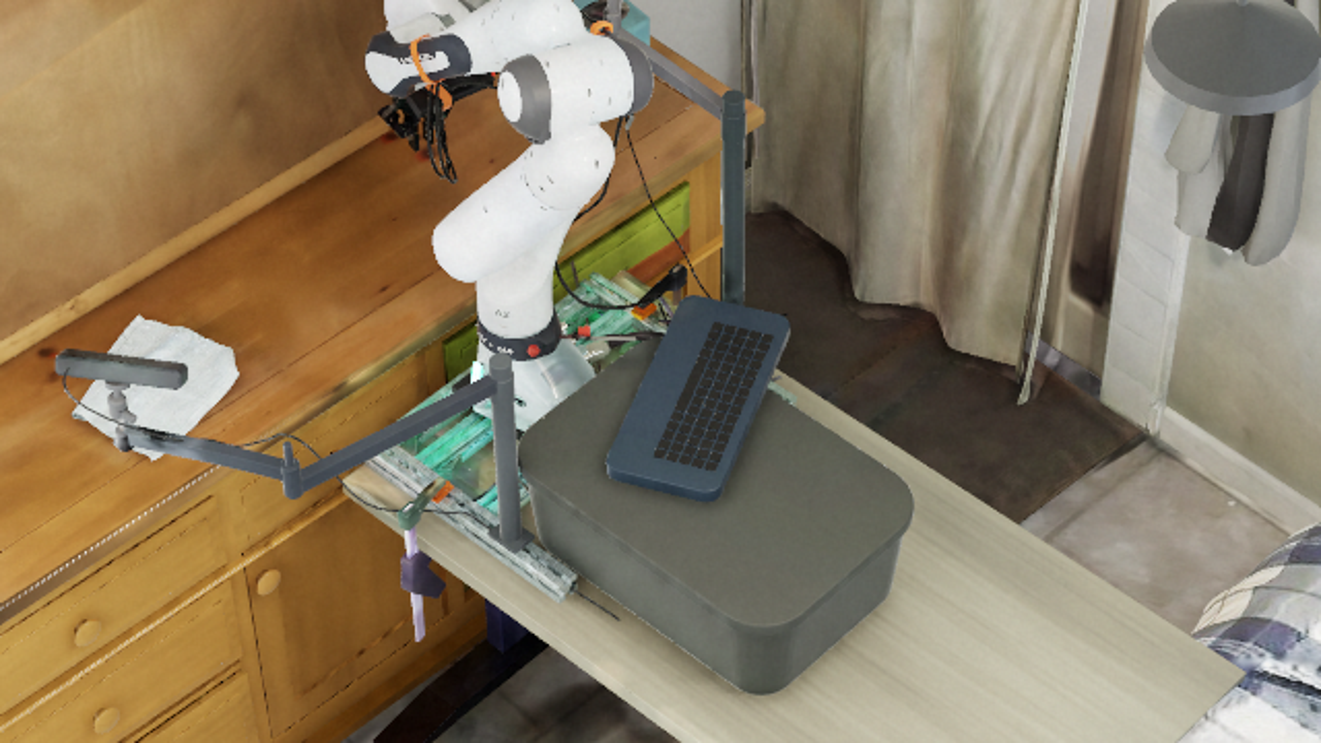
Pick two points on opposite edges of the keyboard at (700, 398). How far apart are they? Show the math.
Real size ≈ 17.5 cm
Edges: (646, 375), (753, 421)
Apparent size = √((753 - 646)² + (421 - 375)²) = 116 px
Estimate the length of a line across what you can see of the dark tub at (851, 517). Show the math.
Real size ≈ 38.0 cm
Edges: (633, 614), (788, 400)
Apparent size = √((788 - 633)² + (614 - 400)²) = 264 px
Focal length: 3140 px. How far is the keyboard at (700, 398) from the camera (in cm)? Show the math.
Distance from the camera = focal length · real size / apparent size = 3140 · 17.5 / 116 = 473.7 cm
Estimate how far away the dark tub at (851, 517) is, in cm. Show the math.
Distance from the camera = focal length · real size / apparent size = 3140 · 38.0 / 264 = 452.0 cm
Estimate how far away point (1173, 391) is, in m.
5.670
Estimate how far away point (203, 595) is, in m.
4.777
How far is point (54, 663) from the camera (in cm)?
459.3
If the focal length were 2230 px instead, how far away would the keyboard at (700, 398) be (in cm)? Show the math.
Distance from the camera = focal length · real size / apparent size = 2230 · 17.5 / 116 = 336.4 cm
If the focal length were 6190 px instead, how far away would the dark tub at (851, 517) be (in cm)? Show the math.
Distance from the camera = focal length · real size / apparent size = 6190 · 38.0 / 264 = 891.0 cm
